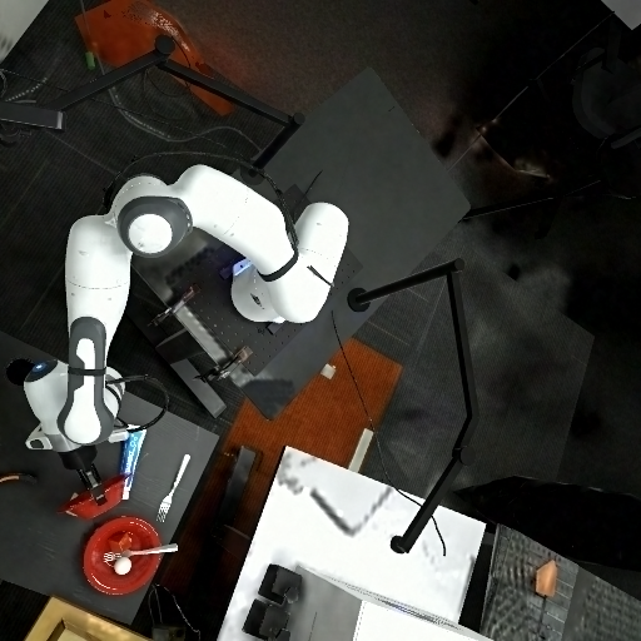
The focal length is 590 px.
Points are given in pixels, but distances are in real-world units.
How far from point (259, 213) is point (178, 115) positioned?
5.355ft

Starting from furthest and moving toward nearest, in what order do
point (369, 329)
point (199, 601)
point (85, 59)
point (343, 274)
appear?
point (369, 329)
point (85, 59)
point (199, 601)
point (343, 274)

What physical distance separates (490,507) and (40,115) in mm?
2367

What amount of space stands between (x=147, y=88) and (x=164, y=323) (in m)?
0.980

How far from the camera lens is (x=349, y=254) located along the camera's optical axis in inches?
64.96

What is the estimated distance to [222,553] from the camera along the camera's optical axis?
2256 mm

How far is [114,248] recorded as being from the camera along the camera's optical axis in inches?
40.18

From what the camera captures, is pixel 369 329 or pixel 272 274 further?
pixel 369 329

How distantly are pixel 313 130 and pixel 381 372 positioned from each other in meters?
1.342

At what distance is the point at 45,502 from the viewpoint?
1427 mm

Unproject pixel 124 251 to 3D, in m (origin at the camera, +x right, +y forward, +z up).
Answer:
(-0.347, 1.044, 0.123)

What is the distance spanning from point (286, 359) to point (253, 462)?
3.163ft

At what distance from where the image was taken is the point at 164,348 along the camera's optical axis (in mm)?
2130

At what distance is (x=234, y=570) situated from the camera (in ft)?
7.573

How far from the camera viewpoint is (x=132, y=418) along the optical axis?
153.7cm

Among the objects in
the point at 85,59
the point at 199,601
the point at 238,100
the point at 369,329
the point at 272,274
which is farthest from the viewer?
the point at 369,329

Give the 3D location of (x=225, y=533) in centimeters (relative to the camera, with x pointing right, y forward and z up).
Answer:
(-35.1, 219.2, -79.3)

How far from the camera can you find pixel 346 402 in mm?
2616

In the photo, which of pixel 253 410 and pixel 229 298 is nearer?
pixel 229 298

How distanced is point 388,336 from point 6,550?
1.796 metres

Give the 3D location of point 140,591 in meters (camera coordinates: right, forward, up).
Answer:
(-0.453, 1.489, -0.684)

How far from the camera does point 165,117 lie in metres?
2.422
